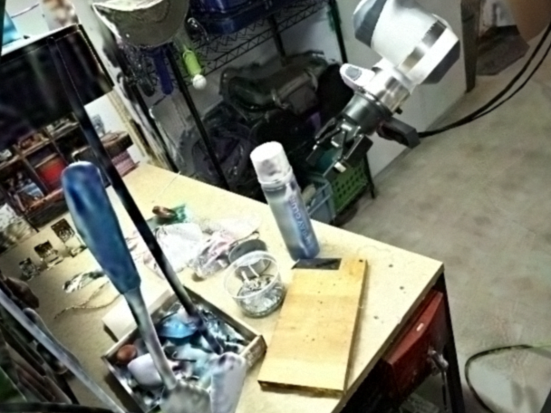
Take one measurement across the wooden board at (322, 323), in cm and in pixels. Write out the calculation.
Real span: about 14.1 cm
Edges: (279, 315), (357, 330)
Span in pixels = sqrt((357 - 279)^2 + (330 - 315)^2) = 79 px
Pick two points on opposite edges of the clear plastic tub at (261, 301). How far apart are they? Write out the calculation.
Real span: about 10.9 cm
Edges: (235, 302), (279, 261)
Span in pixels = sqrt((279 - 235)^2 + (302 - 261)^2) = 60 px
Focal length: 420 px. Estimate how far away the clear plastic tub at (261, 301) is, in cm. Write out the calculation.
Distance = focal length * real span / span in pixels = 420 * 10.9 / 60 = 76.3 cm
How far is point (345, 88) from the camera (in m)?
2.122
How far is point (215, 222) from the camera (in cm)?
110.0
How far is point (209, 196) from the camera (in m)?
1.233
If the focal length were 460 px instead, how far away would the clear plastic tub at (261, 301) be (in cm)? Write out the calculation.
Distance = focal length * real span / span in pixels = 460 * 10.9 / 60 = 83.6 cm
